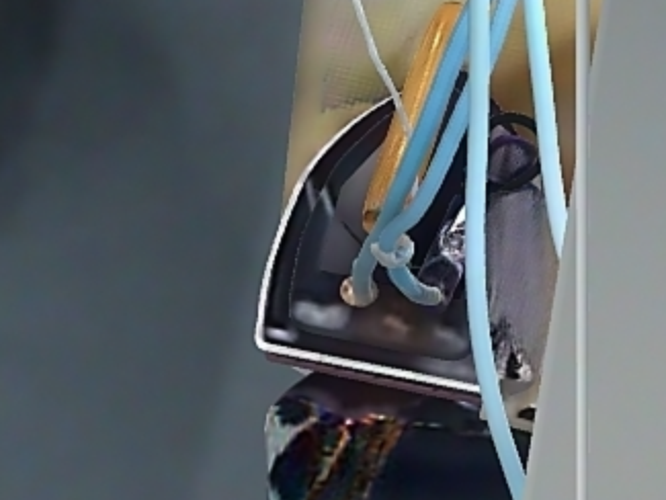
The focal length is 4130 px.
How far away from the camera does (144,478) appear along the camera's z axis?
3056mm

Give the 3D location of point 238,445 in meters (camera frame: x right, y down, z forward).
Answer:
(-0.070, 0.145, 3.066)

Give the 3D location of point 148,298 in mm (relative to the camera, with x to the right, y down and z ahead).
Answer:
(-140, 37, 3135)

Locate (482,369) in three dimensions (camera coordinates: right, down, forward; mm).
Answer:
(64, 51, 1762)

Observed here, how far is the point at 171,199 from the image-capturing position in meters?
3.179

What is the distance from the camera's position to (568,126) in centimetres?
231.3

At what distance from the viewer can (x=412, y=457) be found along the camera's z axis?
86.45 inches

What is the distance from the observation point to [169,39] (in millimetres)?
3255

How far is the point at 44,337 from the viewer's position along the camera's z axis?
3.122 meters

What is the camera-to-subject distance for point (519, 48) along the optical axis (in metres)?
2.342

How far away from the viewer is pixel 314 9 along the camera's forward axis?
2.364 metres

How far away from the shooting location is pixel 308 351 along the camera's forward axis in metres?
2.222
